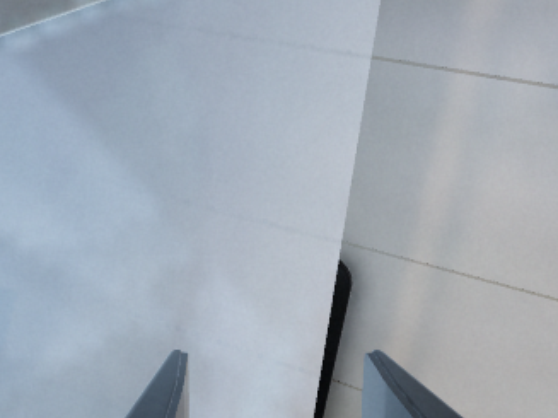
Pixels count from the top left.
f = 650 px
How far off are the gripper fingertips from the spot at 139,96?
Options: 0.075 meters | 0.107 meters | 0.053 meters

0.053 meters

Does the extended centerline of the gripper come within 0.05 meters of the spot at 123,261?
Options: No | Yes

Yes

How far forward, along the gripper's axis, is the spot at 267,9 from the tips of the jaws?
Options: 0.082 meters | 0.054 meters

0.054 meters

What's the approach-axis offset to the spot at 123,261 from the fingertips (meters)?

0.014 meters

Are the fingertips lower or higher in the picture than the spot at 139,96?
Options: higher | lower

lower

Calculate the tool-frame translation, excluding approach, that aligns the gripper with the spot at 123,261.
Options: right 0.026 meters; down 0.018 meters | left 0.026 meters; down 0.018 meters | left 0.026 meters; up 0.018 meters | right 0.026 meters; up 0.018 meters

left 0.026 meters; up 0.018 meters

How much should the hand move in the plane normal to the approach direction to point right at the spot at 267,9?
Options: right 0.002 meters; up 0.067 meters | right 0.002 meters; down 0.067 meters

right 0.002 meters; up 0.067 meters

